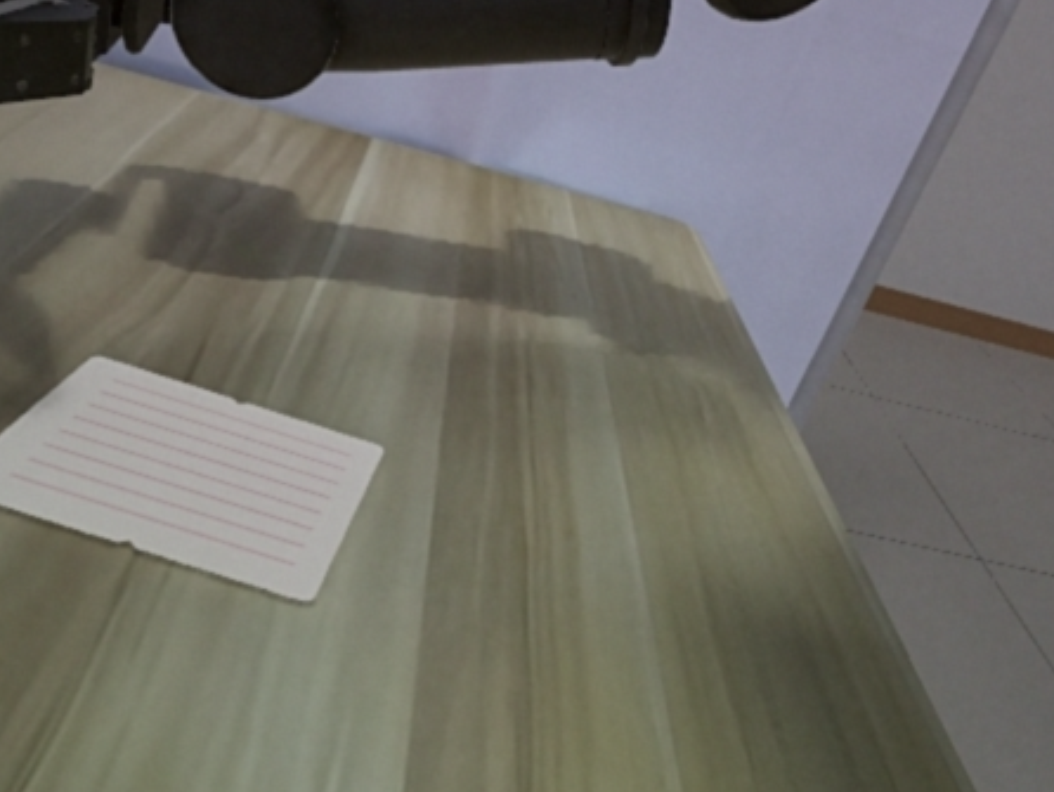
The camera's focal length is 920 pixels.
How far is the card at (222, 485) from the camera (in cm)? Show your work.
Actual size ≈ 13.6 cm
Opposite edges: (18, 420), (349, 526)
Size in the image = √((349 − 18)² + (526 − 420)²) = 348 px
Depth = focal length × actual size ÷ size in the image = 920 × 13.6 ÷ 348 = 36.0 cm
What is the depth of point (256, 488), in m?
0.365
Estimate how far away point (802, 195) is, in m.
0.824
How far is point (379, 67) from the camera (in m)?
0.481
